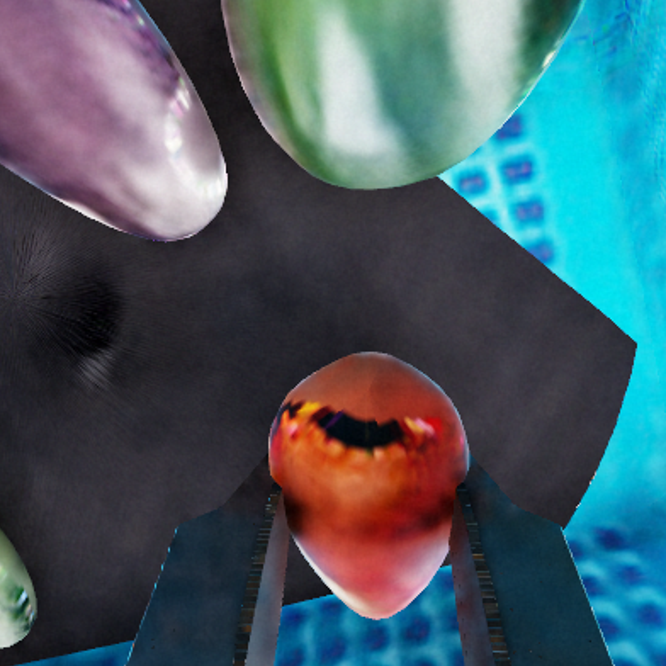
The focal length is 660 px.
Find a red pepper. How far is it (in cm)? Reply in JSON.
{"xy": [337, 456], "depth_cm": 9.7}
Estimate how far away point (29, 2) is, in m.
0.105
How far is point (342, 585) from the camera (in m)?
0.112
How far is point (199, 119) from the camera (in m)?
0.130
